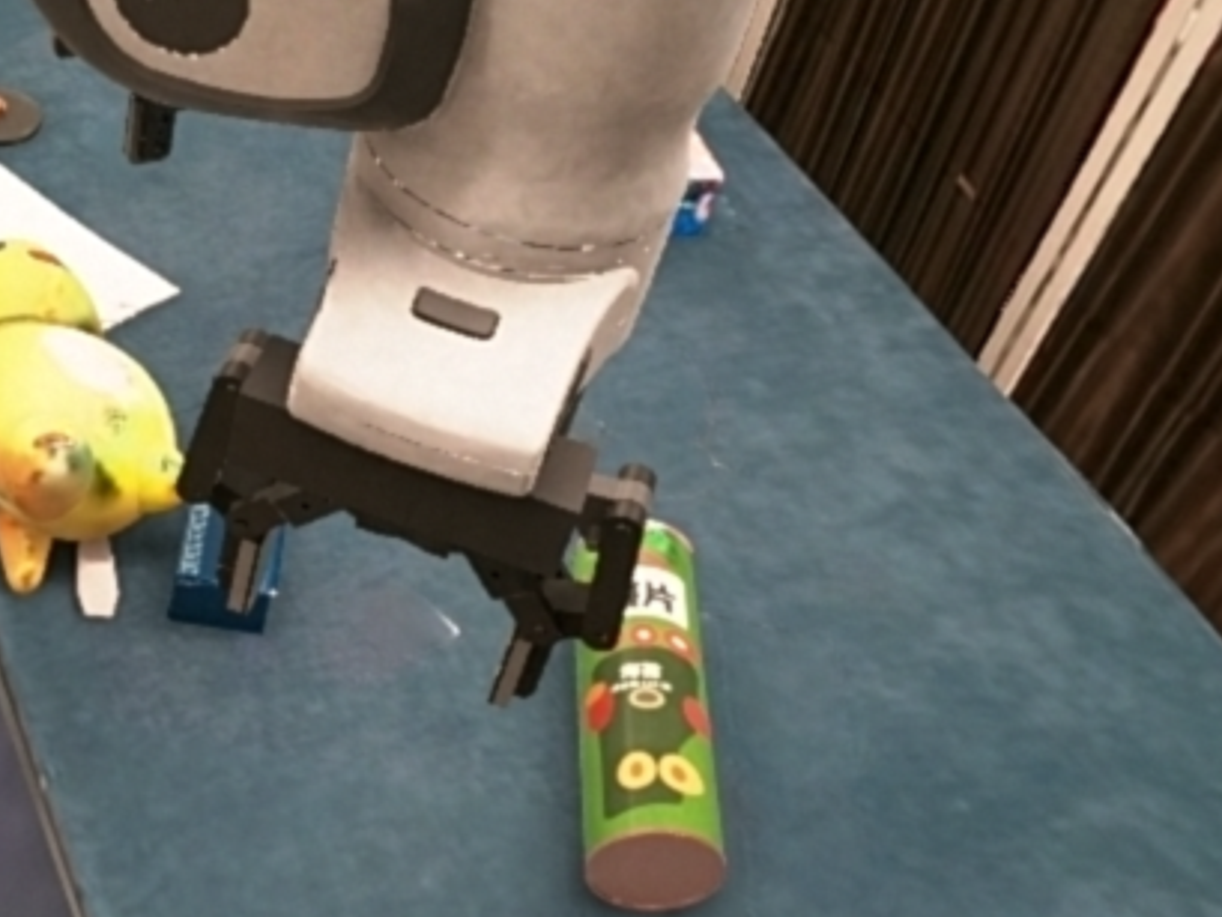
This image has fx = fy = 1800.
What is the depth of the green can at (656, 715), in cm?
91.4
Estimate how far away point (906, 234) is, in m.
1.81
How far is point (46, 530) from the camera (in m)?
0.95
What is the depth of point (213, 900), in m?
0.85
